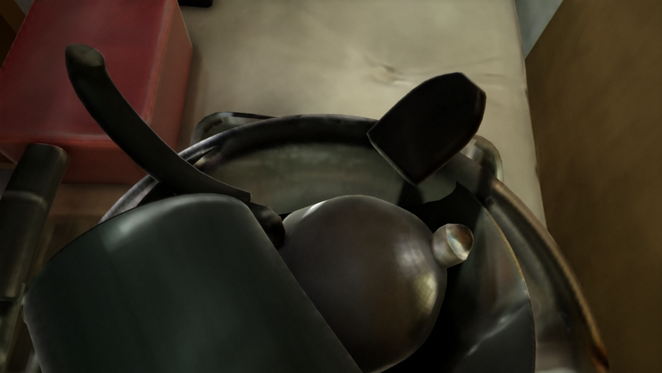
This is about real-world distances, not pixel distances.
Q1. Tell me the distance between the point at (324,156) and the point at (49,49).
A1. approx. 0.210 meters

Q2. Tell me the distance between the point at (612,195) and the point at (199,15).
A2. approx. 0.398 meters

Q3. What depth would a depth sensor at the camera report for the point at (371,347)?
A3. approx. 0.202 meters

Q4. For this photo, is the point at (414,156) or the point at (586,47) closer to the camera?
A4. the point at (414,156)

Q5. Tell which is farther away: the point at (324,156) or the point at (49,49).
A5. the point at (49,49)

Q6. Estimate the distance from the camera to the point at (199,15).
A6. approx. 0.403 meters

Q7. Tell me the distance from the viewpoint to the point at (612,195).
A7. approx. 0.370 meters

